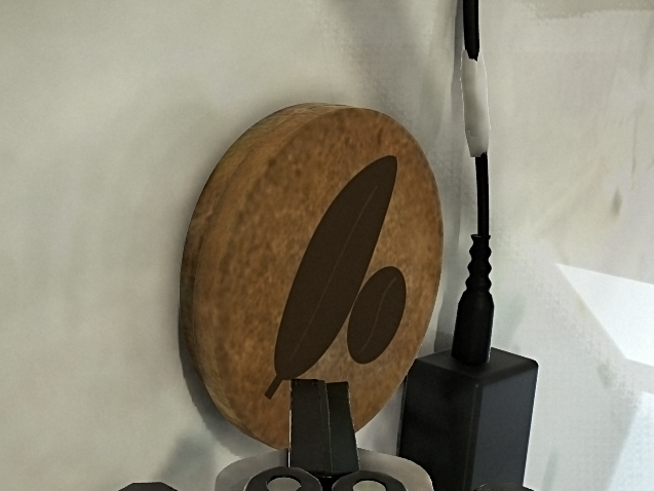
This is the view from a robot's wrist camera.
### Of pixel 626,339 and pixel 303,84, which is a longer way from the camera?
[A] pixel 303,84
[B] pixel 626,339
[B] pixel 626,339

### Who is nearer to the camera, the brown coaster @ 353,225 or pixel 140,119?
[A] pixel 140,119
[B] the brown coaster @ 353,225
[A] pixel 140,119

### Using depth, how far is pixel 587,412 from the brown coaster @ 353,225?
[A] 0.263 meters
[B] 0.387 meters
[A] 0.263 meters

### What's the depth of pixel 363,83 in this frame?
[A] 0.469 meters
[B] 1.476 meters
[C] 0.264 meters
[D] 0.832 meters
[C] 0.264 meters

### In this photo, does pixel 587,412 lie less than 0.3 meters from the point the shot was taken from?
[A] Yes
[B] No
[B] No

